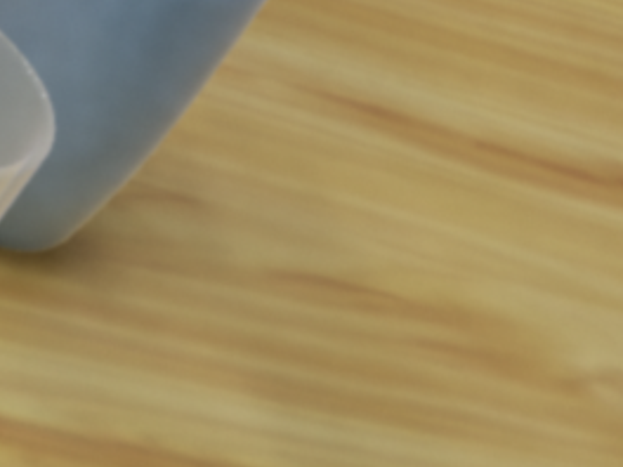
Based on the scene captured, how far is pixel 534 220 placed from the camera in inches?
67.90

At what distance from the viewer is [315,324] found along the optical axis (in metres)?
1.621

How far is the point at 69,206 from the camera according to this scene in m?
1.561

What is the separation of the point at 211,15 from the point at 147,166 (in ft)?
0.419

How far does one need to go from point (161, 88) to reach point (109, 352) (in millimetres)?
74

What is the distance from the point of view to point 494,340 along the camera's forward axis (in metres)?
1.661

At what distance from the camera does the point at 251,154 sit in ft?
5.496

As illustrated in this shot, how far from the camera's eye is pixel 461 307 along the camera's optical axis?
1.666 m

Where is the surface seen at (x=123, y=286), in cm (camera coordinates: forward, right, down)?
(158.8, -5.0, 1.4)

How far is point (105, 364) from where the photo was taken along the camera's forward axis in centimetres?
155.4

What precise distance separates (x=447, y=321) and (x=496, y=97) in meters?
0.133

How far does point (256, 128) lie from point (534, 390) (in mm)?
112

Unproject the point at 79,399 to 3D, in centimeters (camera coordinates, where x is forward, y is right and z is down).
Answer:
(153.5, -5.9, 4.3)

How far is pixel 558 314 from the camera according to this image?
1.689 meters

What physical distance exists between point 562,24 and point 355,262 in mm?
197

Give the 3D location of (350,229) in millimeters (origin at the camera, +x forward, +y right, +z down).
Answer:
(1669, 11, -1)

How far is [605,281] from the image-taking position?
1.717m
